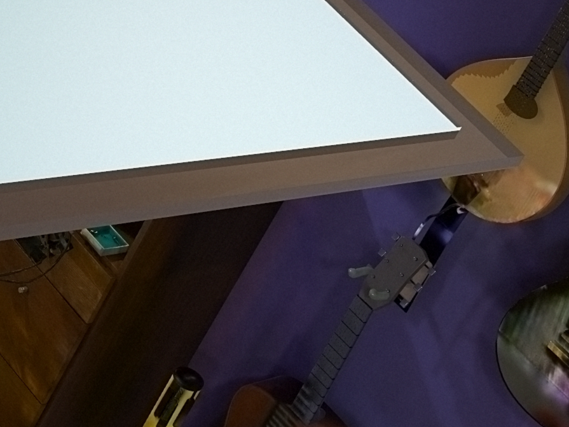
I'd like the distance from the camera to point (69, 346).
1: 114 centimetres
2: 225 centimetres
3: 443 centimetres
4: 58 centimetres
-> 3
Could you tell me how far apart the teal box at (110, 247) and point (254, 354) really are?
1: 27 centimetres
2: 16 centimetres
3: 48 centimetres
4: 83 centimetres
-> 3
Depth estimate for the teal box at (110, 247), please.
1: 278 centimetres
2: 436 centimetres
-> 2
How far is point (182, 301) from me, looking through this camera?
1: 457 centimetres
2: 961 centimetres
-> 1
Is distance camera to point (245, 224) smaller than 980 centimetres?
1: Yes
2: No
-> 1
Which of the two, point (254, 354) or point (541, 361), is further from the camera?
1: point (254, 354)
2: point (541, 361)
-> 1
